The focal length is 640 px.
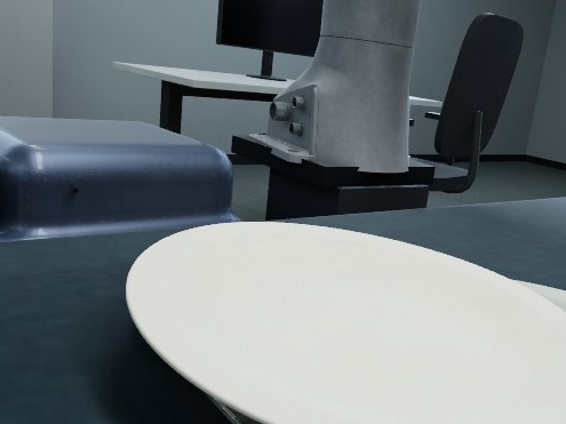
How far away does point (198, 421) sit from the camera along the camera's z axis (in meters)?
0.235

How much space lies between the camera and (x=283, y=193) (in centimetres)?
78.5

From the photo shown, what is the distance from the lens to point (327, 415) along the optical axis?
0.190 meters

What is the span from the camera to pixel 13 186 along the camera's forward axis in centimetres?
56.0

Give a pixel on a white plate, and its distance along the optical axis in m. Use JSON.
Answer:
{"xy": [449, 396], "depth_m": 0.233}

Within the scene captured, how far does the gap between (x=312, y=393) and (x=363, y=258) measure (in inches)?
5.64

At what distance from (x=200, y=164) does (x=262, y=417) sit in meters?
0.488

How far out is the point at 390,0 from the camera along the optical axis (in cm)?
68.7

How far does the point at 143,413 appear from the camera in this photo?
23.7cm

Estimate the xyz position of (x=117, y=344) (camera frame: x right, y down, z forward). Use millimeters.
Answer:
(-71, 58, 289)

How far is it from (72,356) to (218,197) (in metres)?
0.402

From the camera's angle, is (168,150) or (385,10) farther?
(385,10)

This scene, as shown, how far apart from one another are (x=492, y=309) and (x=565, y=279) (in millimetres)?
166

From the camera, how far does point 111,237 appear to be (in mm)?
441

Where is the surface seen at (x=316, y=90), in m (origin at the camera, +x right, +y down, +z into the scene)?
(0.039, -0.133, 0.716)

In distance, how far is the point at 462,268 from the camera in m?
0.347
